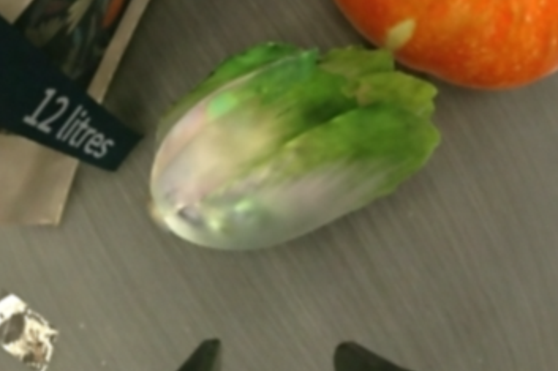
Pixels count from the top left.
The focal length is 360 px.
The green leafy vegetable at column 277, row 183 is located 2.7 inches from the end effector's fingertips.
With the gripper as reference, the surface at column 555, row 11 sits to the right.
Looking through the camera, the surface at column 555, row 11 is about 5.4 inches away.
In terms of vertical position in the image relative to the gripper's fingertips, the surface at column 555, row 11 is further up.
